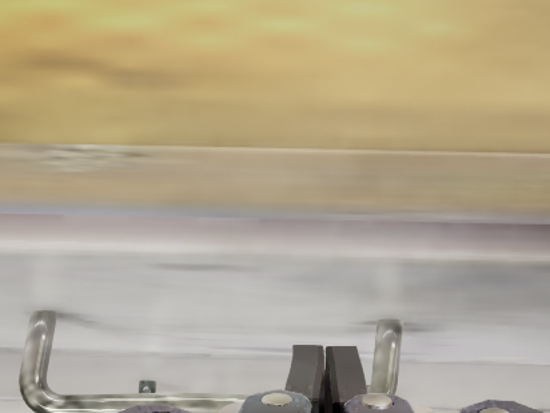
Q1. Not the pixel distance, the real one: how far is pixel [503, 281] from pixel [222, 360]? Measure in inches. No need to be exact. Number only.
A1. 6

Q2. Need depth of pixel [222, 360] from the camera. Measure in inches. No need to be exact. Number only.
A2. 13

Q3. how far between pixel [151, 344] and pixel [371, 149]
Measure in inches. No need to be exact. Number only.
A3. 7

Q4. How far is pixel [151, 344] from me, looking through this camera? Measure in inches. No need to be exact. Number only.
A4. 12

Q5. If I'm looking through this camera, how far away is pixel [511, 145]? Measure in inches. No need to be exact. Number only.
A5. 6

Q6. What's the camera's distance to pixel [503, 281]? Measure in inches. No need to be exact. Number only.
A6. 8

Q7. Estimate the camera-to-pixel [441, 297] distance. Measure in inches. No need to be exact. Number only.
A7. 9

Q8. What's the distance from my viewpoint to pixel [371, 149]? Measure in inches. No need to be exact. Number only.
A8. 6

